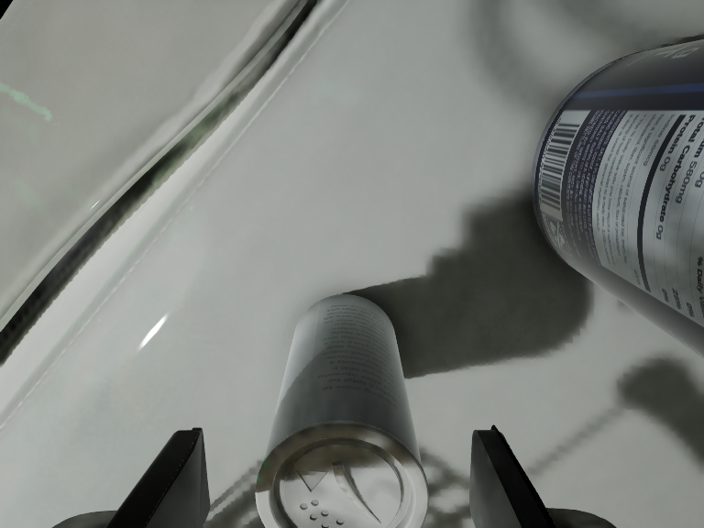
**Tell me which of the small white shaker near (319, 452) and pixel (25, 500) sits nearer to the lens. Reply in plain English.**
The small white shaker near (319, 452), by the look of it.

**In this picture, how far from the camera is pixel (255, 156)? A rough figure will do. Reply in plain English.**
Roughly 8 in.

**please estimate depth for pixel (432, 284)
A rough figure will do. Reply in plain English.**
The depth is 8 in.

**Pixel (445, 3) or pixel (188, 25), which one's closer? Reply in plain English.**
I'd say pixel (445, 3).

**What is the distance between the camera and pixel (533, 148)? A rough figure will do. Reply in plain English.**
Estimated at 8 in.

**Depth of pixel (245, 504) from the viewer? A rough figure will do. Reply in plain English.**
9 in, roughly.

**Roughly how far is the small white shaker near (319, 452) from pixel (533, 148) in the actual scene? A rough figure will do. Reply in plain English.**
About 5 in, straight-line.

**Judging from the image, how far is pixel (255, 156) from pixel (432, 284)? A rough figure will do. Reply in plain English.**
My estimate is 3 in.

